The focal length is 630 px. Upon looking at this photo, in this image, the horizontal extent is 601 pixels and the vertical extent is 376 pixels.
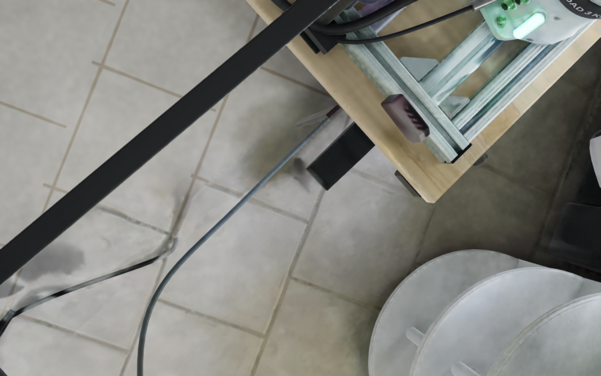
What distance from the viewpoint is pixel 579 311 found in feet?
3.504

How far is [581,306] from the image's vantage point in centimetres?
106.8

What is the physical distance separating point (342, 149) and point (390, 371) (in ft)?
1.870

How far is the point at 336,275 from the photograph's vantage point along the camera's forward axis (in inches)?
63.58

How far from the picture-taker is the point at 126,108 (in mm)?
1500

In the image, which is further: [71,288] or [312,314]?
[312,314]

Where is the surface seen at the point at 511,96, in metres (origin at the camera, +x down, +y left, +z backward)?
(-0.124, -0.287, -0.862)

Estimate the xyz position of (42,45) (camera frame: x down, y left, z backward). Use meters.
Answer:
(-0.327, 0.593, -1.460)

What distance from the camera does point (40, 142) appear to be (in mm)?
1469

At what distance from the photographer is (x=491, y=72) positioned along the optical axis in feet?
2.944

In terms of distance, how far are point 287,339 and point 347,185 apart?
41.6 centimetres

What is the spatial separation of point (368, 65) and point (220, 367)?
3.288 ft

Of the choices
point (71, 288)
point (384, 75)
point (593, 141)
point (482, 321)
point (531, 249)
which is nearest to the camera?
point (384, 75)

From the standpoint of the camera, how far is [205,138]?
5.045 feet

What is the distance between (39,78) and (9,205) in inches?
11.79

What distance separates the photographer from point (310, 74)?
5.176 feet

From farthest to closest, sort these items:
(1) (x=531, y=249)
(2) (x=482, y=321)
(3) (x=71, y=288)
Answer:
(1) (x=531, y=249), (3) (x=71, y=288), (2) (x=482, y=321)

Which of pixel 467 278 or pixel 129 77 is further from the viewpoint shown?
pixel 467 278

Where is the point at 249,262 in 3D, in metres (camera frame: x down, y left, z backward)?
(0.185, 0.126, -1.572)

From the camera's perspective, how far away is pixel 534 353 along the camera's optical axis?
3.462 ft

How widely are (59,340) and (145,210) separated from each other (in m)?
0.365

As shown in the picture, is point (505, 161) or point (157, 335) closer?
point (157, 335)

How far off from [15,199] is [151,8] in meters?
0.545
